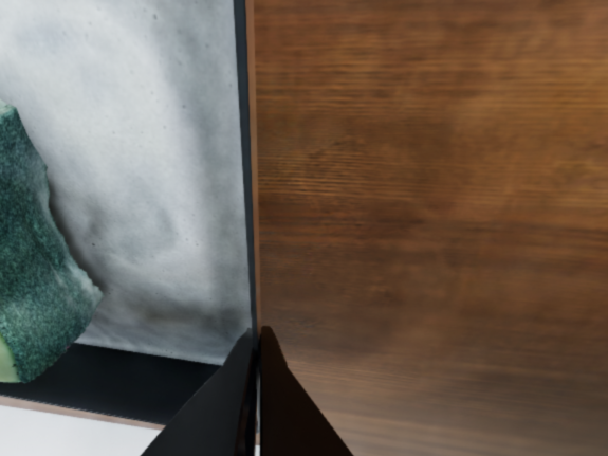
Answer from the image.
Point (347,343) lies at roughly 27.4 cm from the camera.
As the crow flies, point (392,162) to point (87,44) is 12.8 cm.
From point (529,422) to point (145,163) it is 38.8 cm.
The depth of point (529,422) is 33.2 cm.
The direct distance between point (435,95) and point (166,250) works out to 12.5 cm.
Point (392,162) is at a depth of 16.7 cm.
